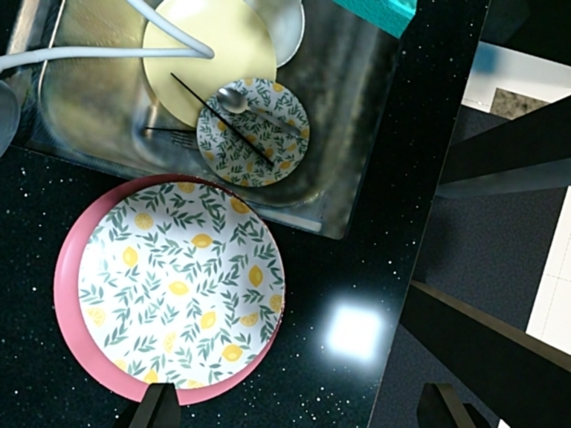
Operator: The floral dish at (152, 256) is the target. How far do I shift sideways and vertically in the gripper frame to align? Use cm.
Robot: Left 13.9 centimeters, down 5.4 centimeters
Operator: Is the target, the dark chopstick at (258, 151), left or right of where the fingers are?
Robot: Left
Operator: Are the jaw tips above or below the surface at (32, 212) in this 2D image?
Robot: Below
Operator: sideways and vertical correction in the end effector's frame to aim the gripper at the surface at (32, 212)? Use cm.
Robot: Left 27.2 centimeters, down 1.8 centimeters
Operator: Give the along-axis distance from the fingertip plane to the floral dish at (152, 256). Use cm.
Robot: 17.0 centimeters
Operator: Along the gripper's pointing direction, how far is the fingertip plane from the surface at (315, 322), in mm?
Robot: 151 millimeters
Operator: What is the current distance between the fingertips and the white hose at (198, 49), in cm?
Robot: 34.4 centimeters
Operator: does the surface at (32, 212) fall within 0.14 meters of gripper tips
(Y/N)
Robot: N
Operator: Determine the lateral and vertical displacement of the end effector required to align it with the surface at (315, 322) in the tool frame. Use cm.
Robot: Right 2.7 centimeters, down 12.2 centimeters
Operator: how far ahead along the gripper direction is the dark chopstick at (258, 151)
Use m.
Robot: 0.435 meters
